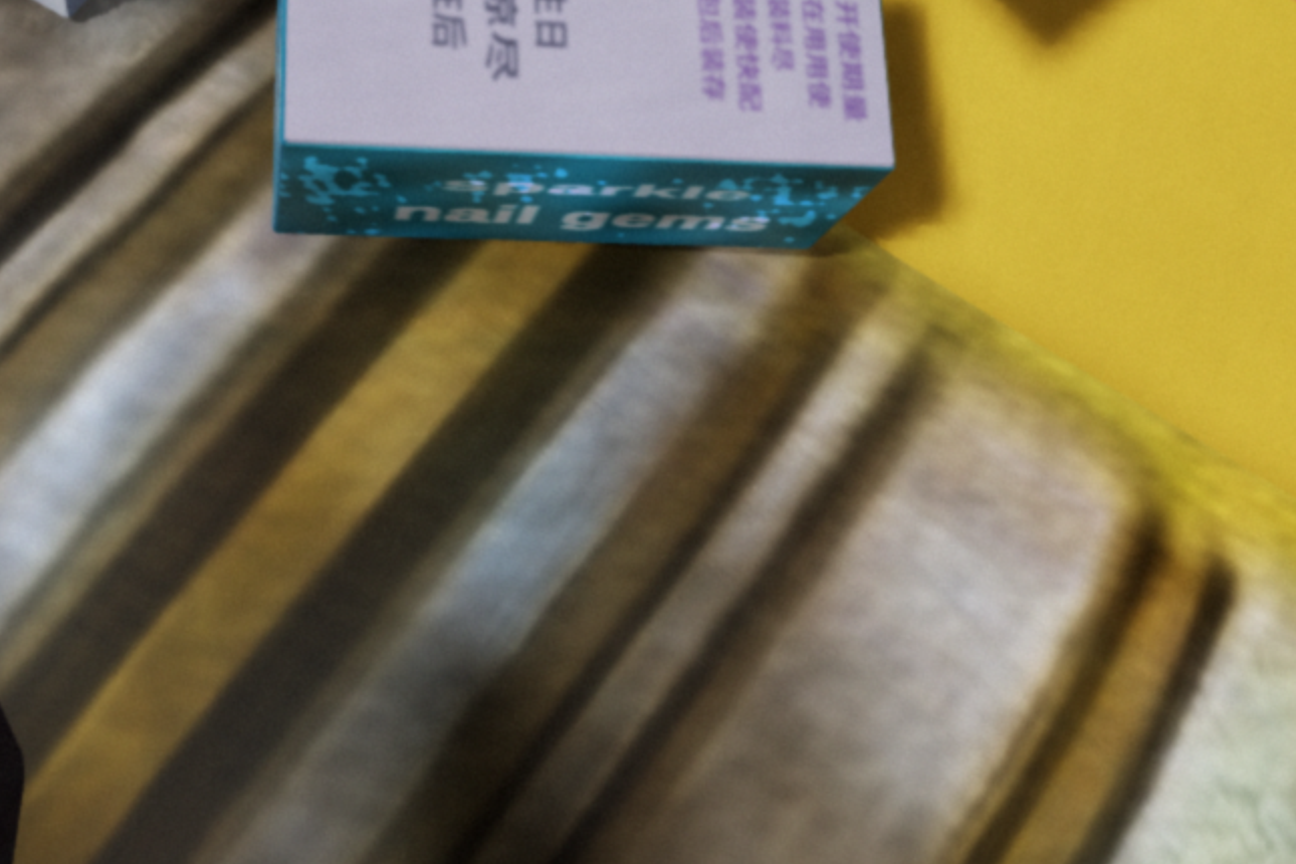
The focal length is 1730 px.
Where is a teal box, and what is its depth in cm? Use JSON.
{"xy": [778, 79], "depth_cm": 19.0}
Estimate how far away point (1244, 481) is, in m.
0.223
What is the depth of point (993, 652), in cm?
19.8
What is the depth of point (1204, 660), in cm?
20.5
